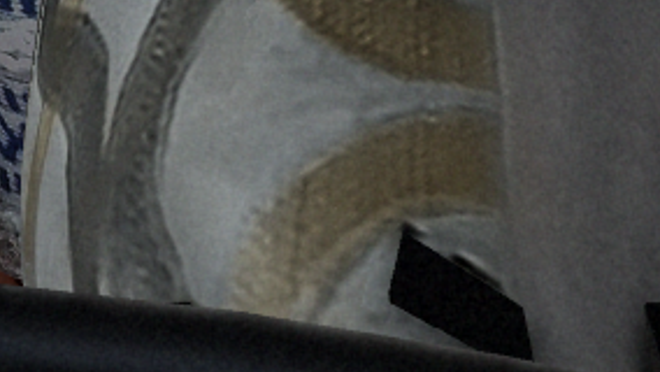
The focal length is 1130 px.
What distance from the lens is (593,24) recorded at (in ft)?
0.676

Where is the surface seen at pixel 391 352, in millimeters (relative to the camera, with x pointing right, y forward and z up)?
(2, 32, -5)

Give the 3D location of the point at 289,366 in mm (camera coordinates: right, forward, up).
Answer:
(-1, 32, -5)

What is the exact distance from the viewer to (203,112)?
19.3cm

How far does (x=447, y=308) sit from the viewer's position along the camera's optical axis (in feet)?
0.470

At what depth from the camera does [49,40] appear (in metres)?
0.275

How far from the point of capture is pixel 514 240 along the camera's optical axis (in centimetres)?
15.8

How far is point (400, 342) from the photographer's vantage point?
0.033 m

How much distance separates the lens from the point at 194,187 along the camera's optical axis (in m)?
0.187

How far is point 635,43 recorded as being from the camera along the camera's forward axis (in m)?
0.212

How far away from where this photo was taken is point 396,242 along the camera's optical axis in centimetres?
15.5

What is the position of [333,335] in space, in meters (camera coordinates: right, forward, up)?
(0.000, 0.033, -0.004)
